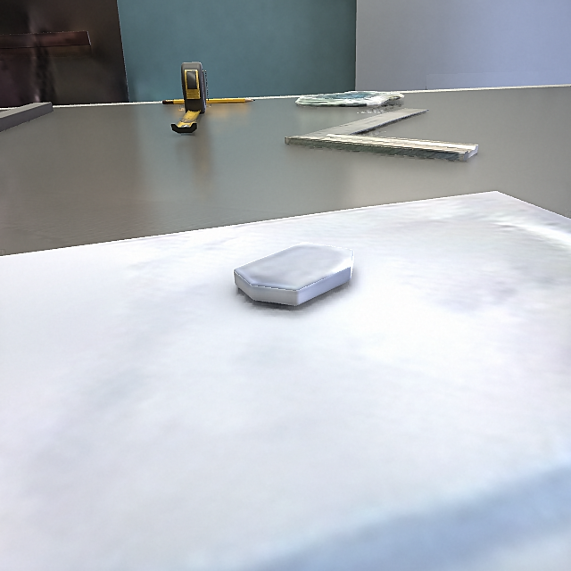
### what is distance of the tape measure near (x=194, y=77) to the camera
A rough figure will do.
23 inches.

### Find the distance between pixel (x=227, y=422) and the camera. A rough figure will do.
3 inches.

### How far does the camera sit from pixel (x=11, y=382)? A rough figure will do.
4 inches.

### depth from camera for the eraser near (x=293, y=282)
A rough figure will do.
5 inches.

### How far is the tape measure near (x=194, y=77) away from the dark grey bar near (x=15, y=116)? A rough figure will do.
9 inches.

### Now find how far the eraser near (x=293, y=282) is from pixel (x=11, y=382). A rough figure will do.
3 inches.

